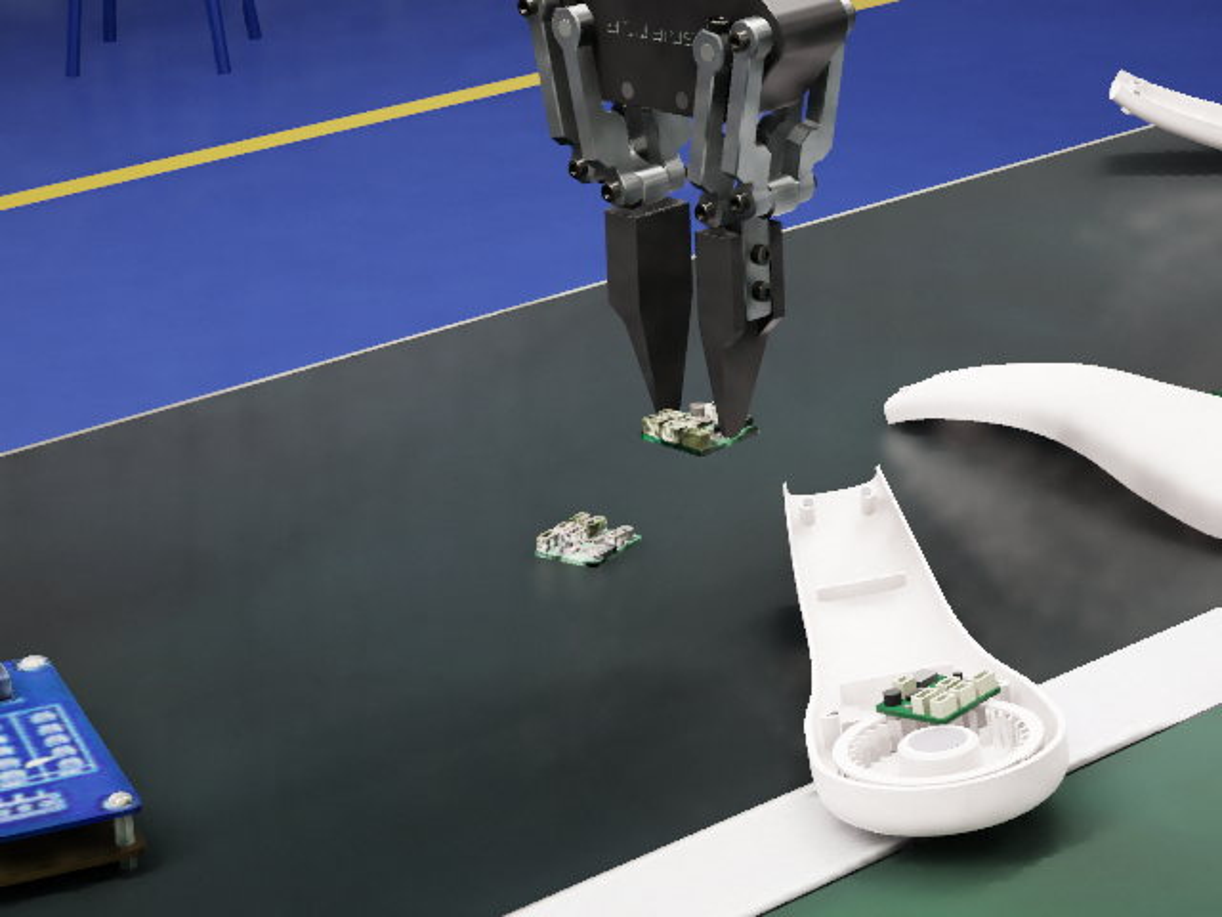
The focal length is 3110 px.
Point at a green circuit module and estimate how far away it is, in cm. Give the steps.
Pixel: (948, 700)
Edge pixels: (882, 697), (994, 697)
Apparent span = 994 − 882 = 112 px
Physical span ≈ 2.8 cm
Depth = focal length × physical span / apparent span = 3110 × 2.8 / 112 = 77.8 cm
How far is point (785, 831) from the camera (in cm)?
76.4
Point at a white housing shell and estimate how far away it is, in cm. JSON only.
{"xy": [1196, 123], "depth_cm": 129.6}
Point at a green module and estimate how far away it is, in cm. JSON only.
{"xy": [678, 436], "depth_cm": 83.7}
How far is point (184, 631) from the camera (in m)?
0.90
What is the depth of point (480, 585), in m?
0.92
